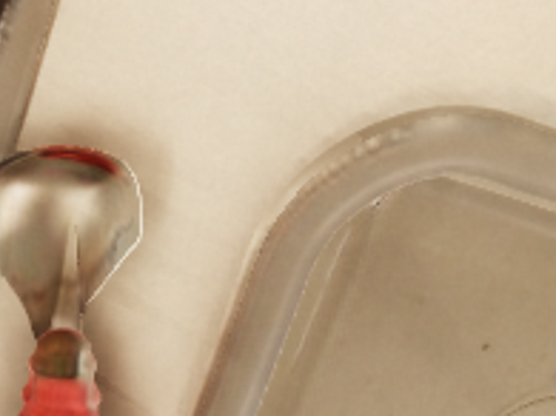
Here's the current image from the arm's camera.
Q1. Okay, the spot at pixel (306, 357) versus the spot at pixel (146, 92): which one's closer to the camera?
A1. Should be the spot at pixel (146, 92).

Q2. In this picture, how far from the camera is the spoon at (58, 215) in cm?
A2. The camera is 17.9 cm from the spoon at (58, 215).

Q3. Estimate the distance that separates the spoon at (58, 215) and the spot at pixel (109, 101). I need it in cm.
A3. I'd say 2.4 cm.

